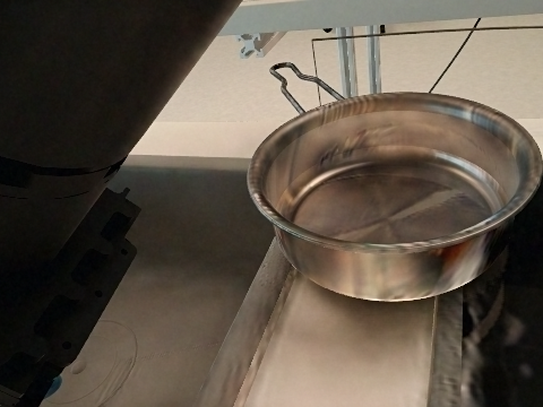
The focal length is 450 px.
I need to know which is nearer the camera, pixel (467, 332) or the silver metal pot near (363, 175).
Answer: Pixel (467, 332).
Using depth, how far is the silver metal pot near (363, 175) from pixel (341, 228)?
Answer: 37 millimetres.
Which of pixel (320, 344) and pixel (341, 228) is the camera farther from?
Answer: Pixel (341, 228).
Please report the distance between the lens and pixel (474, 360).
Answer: 120 millimetres.
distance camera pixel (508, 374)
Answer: 115 millimetres.
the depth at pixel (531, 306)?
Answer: 129 millimetres.
